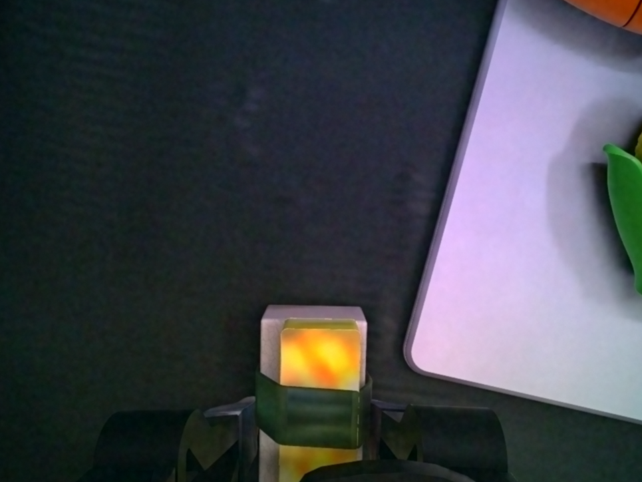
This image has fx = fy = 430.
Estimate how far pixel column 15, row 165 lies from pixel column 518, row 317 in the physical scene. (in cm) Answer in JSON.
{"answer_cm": 20.9}
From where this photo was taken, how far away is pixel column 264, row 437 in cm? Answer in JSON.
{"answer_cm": 15.9}
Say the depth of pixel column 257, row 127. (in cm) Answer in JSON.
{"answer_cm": 17.0}
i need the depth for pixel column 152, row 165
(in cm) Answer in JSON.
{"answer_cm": 17.2}
